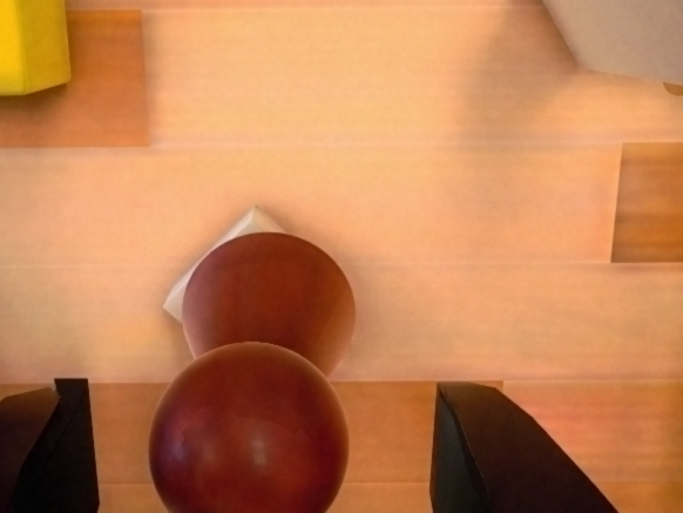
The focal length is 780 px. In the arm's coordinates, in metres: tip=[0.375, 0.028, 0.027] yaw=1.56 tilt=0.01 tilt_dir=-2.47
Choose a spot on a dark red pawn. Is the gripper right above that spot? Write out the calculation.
Dark red pawn: pixel (281, 291)
Where the gripper would land: (275, 321)
Error right in the picture ≈ 0.003 m
Error up in the picture ≈ 0.015 m
Picture right, in the arm's axes = (cos(yaw), sin(yaw)) = (cos(1.56), sin(1.56)) = (0.011, 1.000)
Picture up, in the arm's axes = (-sin(yaw), cos(yaw)) = (-1.000, 0.011)
Move = error right × picture right + error up × picture up = 0.003 × (0.011, 1.000) + 0.015 × (-1.000, 0.011) = (-0.015, 0.003) m
New position = tip + move = (0.375, 0.028) + (-0.015, 0.003) = (0.360, 0.031) m
Length of the move = √((-0.015)² + 0.003²) = 0.015 m
Lined up (within 0.02 m)? 0.015 < 0.02, so yes
